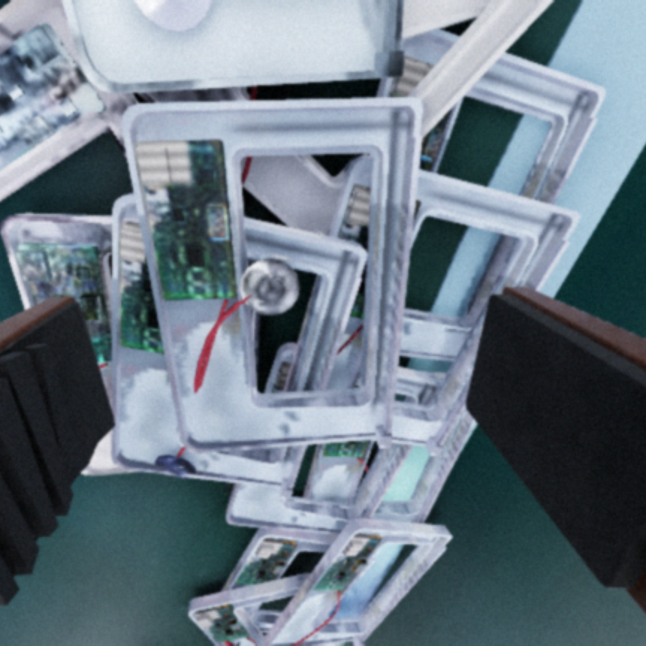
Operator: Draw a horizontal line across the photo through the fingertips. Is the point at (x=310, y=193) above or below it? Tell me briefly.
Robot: In the photo, the point at (x=310, y=193) is above the fingertips.
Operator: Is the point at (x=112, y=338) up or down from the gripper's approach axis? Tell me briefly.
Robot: It's down in the gripper's frame.
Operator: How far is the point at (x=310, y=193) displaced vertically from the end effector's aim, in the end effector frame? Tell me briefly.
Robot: 1.1 inches up.
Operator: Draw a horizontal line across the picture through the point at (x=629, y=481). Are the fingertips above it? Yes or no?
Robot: Yes.
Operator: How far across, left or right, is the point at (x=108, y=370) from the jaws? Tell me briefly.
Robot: 2.3 inches to the left.
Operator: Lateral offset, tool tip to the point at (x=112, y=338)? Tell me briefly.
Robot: Looks like 2.0 inches to the left.
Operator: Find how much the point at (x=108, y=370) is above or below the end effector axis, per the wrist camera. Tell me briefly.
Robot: Go 1.1 inches down.
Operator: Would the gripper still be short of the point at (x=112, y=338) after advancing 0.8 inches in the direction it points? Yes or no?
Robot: Yes
